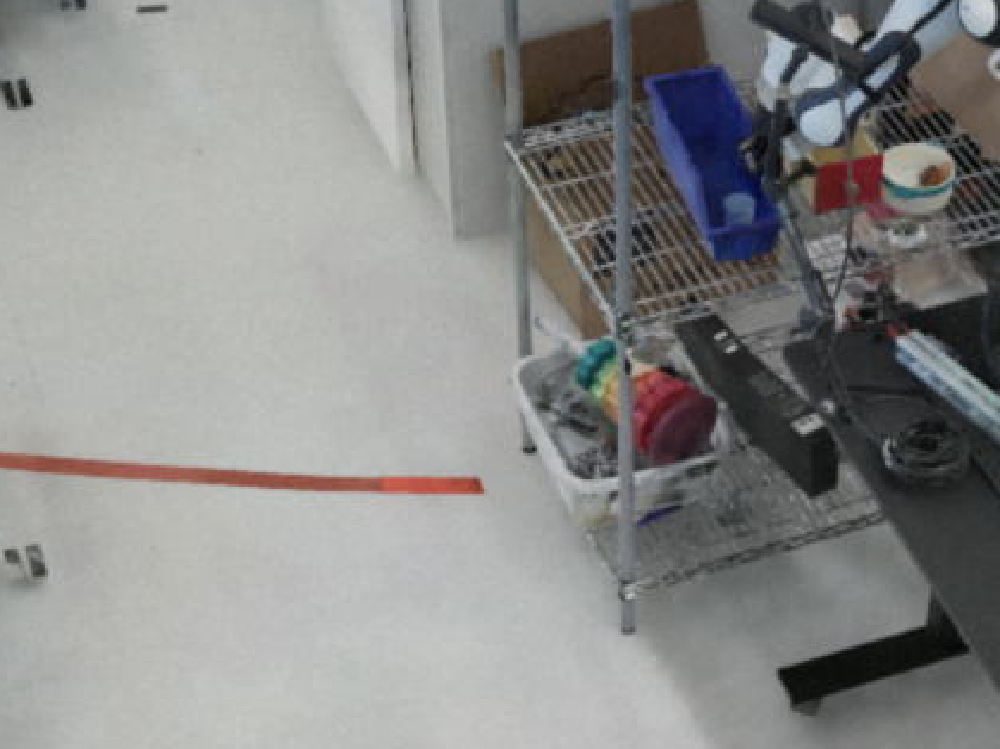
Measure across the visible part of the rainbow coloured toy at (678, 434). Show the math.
Actual span ≈ 15.1 cm
Endpoints: (651, 462), (713, 400)
Span in pixels = √((713 − 651)² + (462 − 400)²) = 88 px
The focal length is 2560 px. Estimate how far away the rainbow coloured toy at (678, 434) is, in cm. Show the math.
Distance from the camera = focal length × actual span ÷ span in pixels = 2560 × 15.1 ÷ 88 = 439.3 cm
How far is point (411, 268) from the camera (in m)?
5.200
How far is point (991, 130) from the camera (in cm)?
434.6
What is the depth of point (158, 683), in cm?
434.0
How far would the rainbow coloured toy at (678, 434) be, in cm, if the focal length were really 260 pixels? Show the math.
Distance from the camera = focal length × actual span ÷ span in pixels = 260 × 15.1 ÷ 88 = 44.6 cm
